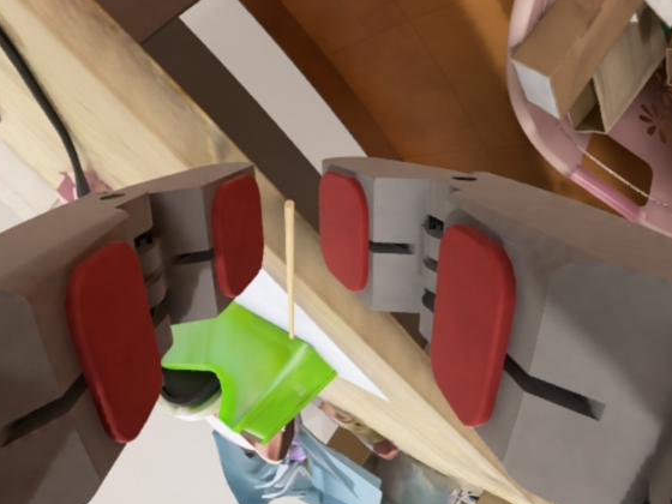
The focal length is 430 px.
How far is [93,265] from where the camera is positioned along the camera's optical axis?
0.052m

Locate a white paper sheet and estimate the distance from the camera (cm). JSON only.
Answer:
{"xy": [303, 330], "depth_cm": 27.7}

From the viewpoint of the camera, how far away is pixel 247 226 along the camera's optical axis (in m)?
0.119

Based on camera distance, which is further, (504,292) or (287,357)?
(287,357)

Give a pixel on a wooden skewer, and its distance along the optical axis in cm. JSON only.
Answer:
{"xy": [288, 221], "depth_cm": 14.3}

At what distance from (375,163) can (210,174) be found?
1.82 inches

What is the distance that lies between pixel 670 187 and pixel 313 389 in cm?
47.8

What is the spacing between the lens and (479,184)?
8.3 centimetres

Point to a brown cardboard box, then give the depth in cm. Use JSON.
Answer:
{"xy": [550, 52], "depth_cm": 30.7}

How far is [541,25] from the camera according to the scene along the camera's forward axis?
316 millimetres

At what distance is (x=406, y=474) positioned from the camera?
0.719 m

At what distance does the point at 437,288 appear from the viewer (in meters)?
0.073

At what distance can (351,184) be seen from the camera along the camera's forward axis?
105 mm

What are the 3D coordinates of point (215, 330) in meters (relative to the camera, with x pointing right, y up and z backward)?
(-0.099, -0.064, -0.338)

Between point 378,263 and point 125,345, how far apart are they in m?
0.063

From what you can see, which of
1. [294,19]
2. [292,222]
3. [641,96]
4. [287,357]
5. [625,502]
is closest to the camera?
[625,502]

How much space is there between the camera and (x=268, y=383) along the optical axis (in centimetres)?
29.4

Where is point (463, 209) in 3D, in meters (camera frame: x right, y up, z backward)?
(0.020, 0.007, -0.066)

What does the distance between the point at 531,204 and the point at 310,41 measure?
1.195 meters

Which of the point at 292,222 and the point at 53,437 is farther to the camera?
the point at 292,222
